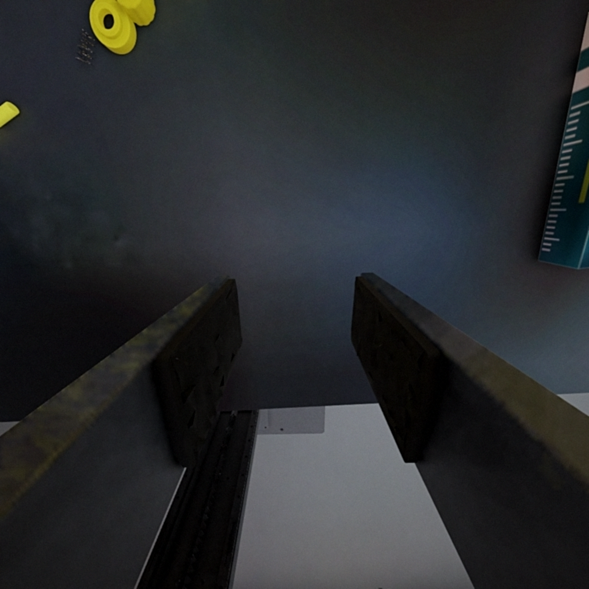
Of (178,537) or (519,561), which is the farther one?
(178,537)

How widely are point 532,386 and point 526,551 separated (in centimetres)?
1.5

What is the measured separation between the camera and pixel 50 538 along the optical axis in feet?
0.07

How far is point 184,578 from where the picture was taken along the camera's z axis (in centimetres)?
36.4

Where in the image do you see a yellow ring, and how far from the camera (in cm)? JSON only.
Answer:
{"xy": [113, 40], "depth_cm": 13.9}

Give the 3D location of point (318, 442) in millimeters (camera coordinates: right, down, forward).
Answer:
(133, 801, 1277)

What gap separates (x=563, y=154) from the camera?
0.16 metres

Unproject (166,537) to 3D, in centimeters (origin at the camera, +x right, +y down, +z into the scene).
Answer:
(-22.4, 42.6, 41.2)

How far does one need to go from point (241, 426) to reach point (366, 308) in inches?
28.23

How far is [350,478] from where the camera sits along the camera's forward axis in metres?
1.38

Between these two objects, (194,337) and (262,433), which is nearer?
(194,337)

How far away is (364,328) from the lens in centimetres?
6.5

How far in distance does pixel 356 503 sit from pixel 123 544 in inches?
76.60

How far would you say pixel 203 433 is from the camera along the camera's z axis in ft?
0.16

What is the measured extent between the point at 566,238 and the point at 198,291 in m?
0.25

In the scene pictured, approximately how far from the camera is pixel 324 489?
1411 millimetres

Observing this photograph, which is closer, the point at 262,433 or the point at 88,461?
the point at 88,461

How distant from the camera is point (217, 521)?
456 millimetres
